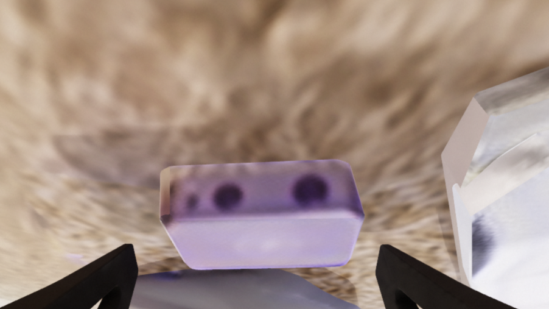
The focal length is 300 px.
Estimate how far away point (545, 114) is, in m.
0.08
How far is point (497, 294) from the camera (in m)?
0.16
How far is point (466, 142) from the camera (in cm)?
9.2
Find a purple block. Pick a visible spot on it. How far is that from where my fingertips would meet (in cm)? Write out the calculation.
Where the fingertips would meet: pixel (253, 257), depth ~ 11.1 cm
Purple block: pixel (275, 228), depth ~ 10.4 cm
Forward = object depth - fingertip depth = 10.4 - 11.1 = -0.7 cm
Right of the fingertips ~ 0.7 cm
Down from the fingertips ~ -1.3 cm
Distance = sqrt(forward**2 + right**2 + down**2) = sqrt((-0.7)**2 + 0.7**2 + (-1.3)**2) = 1.6 cm
